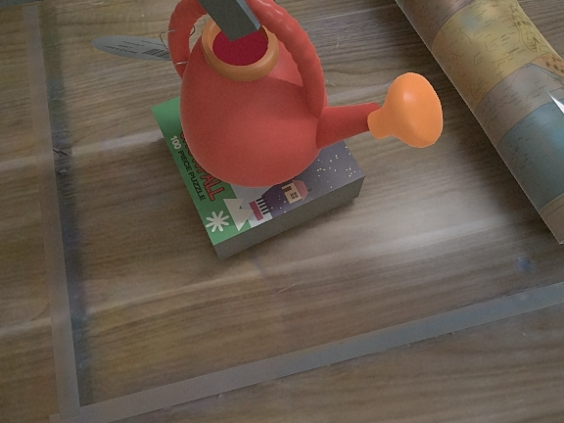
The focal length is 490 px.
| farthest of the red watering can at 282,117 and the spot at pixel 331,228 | spot at pixel 331,228 |
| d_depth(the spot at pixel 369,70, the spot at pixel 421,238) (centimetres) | 7.3 |
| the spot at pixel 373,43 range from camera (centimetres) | 56.3 |
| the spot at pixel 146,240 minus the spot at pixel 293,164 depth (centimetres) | 9.2 |
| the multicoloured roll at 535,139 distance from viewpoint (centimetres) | 42.2 |
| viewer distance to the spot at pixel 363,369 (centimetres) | 43.2 |
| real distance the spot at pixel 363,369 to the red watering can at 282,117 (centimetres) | 23.2 |
